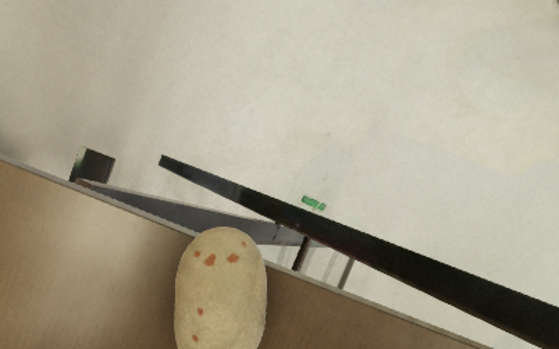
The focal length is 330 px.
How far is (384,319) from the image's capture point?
166mm

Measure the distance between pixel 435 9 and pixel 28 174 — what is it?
1003mm

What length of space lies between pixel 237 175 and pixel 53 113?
0.493m

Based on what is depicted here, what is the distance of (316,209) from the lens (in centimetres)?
88.0

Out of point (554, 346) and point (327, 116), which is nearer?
point (554, 346)

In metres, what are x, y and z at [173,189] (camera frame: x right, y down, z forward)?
(-0.282, 0.046, 0.835)

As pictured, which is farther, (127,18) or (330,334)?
(127,18)

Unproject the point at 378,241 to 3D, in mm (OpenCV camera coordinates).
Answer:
(96, 71, 345)

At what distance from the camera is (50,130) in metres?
0.801

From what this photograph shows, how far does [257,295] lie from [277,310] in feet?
0.118

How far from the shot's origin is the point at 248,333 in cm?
12.3

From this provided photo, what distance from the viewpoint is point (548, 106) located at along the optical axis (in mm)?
961

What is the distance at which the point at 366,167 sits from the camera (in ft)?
2.951

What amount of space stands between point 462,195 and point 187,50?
790mm

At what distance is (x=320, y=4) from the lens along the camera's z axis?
89.7 cm

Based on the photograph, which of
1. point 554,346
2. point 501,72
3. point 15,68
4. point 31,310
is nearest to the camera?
point 31,310

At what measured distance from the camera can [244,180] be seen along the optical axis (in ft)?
2.819

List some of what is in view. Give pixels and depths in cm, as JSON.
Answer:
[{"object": "beige potato", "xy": [225, 306], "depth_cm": 11.8}]
